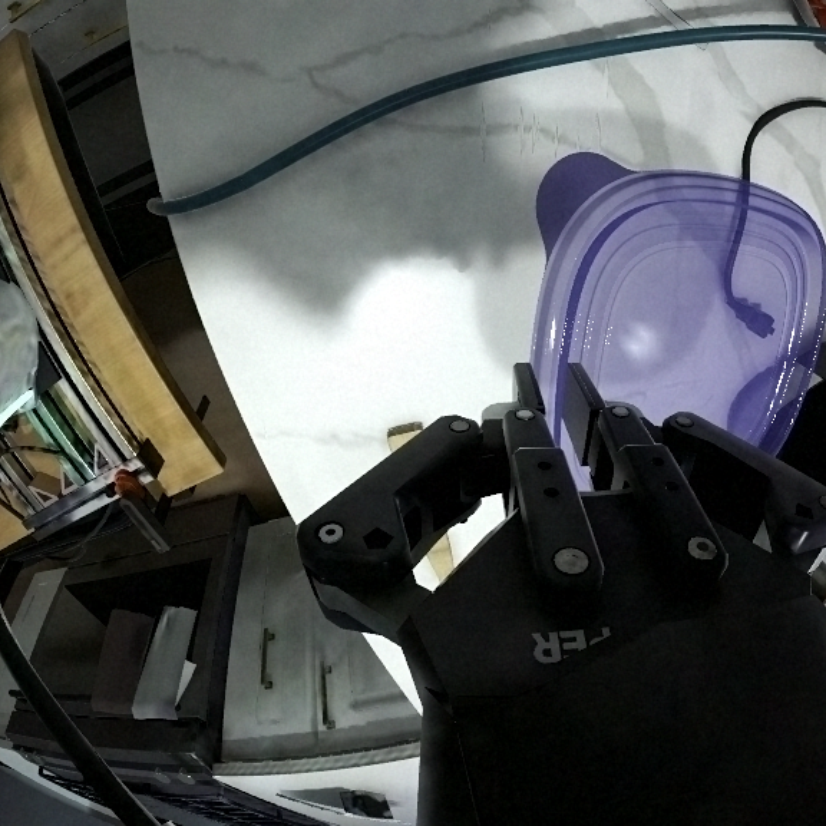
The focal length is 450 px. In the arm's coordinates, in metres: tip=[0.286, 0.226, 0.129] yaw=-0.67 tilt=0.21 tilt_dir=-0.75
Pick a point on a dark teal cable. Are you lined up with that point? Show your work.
Dark teal cable: pixel (324, 138)
Where the gripper would land: (475, 299)
Offset right in the picture ≈ -0.076 m
Offset up in the picture ≈ 0.096 m
Picture right, in the arm's axes = (cos(yaw), sin(yaw)) = (cos(-0.67), sin(-0.67)) = (0.784, -0.621)
Picture up, in the arm's axes = (-sin(yaw), cos(yaw)) = (0.621, 0.784)
Move = offset right * picture right + offset up * picture up = -0.076 * (0.784, -0.621) + 0.096 * (0.621, 0.784) = (0.000, 0.122) m
New position = tip + move = (0.286, 0.226) + (0.000, 0.122) = (0.286, 0.348) m
Length of the move = sqrt(0.000^2 + 0.122^2) = 0.122 m
Lined up (within 0.02 m)? 0.122 >= 0.02, so no
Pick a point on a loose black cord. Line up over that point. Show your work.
Loose black cord: pixel (746, 161)
Where the gripper would land: (475, 299)
Offset right in the picture ≈ 0.196 m
Offset up in the picture ≈ 0.103 m
Picture right, in the arm's axes = (cos(yaw), sin(yaw)) = (cos(-0.67), sin(-0.67)) = (0.784, -0.621)
Picture up, in the arm's axes = (-sin(yaw), cos(yaw)) = (0.621, 0.784)
Move = offset right * picture right + offset up * picture up = 0.196 * (0.784, -0.621) + 0.103 * (0.621, 0.784) = (0.218, -0.041) m
New position = tip + move = (0.286, 0.226) + (0.218, -0.041) = (0.504, 0.185) m
Length of the move = sqrt(0.218^2 + (-0.041)^2) = 0.222 m
Already lined up (within 0.02 m)? 0.222 >= 0.02, so no
